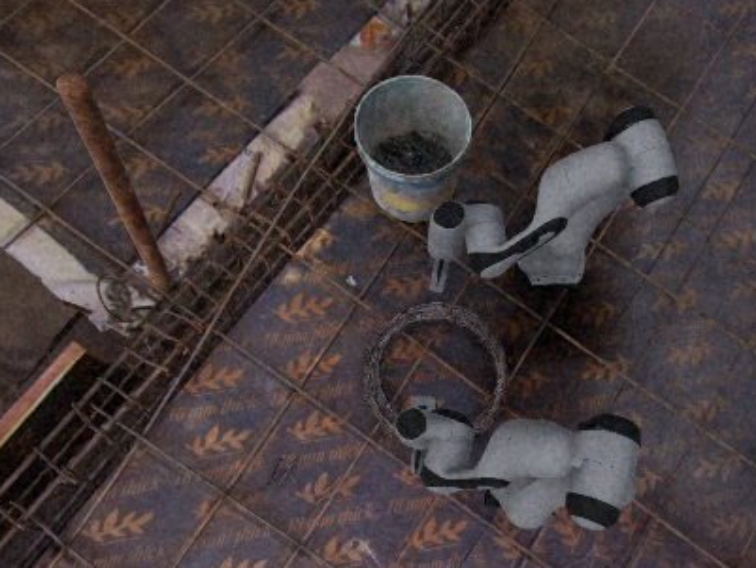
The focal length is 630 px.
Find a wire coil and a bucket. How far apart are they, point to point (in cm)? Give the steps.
Wire coil: at (372, 367), depth ≈ 184.4 cm
Bucket: at (396, 104), depth ≈ 182.8 cm
Offset across the image ≈ 76.1 cm
Depth offset = 184.4 − 182.8 = 1.6 cm
Total distance = √(offset across the image² + depth offset²) = √(76.1² + 1.6²) = 76.1 cm
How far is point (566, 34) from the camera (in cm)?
216.3
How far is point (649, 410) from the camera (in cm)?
193.8
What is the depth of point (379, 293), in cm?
192.6
